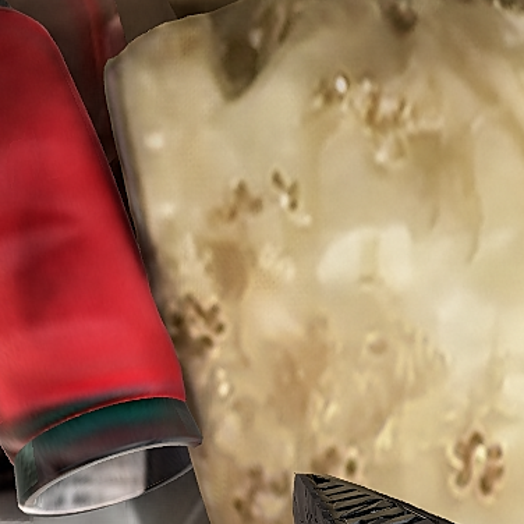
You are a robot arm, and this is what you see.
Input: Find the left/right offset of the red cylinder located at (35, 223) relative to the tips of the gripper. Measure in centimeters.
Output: left by 1.8 cm
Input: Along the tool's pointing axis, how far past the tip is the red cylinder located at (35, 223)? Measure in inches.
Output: 1.9 in
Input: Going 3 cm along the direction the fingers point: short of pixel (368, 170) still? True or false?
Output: true
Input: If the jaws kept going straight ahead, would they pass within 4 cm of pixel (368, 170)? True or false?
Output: false
